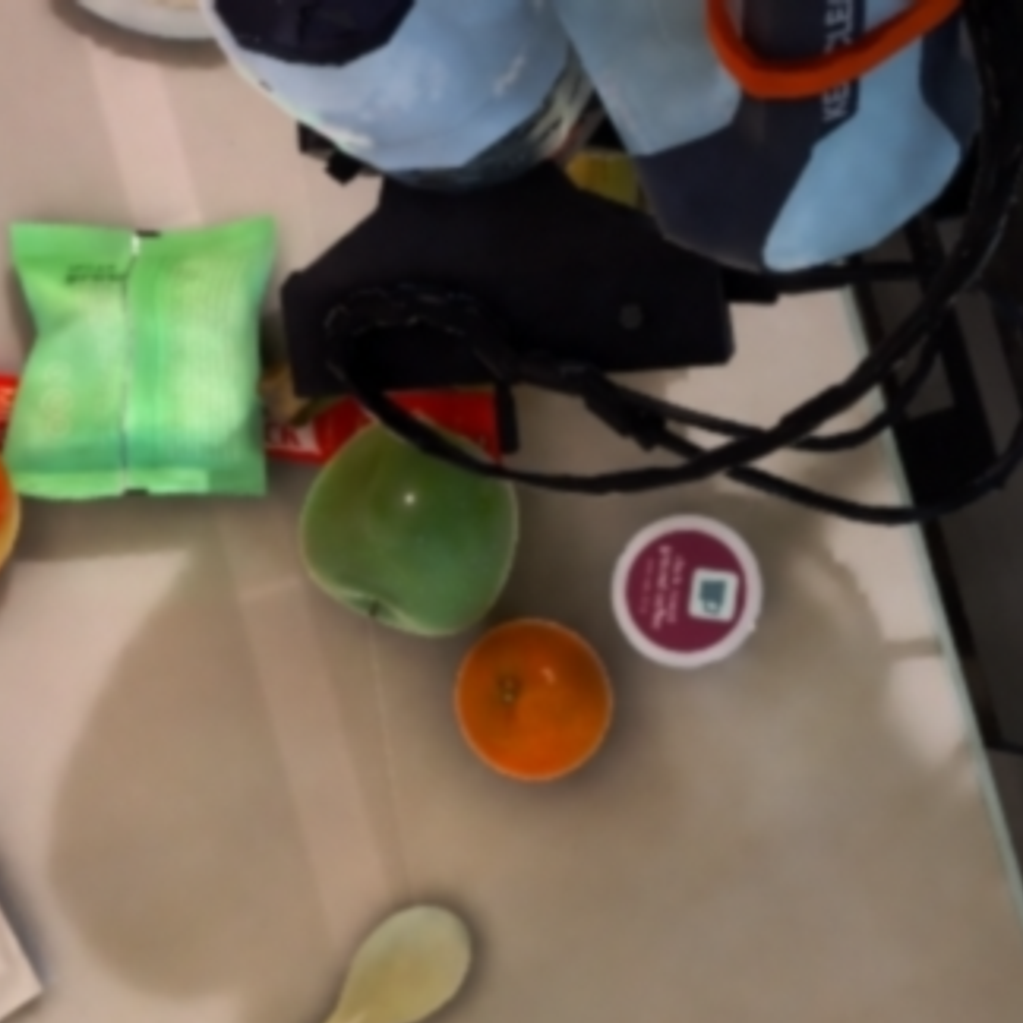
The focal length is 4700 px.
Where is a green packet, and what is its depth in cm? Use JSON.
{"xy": [156, 374], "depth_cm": 159.9}
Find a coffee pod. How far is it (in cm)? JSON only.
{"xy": [658, 598], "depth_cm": 155.2}
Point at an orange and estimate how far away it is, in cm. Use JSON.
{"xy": [535, 677], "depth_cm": 155.9}
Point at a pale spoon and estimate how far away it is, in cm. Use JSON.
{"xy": [437, 958], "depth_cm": 160.2}
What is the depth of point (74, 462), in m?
1.603
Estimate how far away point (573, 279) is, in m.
1.401
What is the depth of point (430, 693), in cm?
161.0
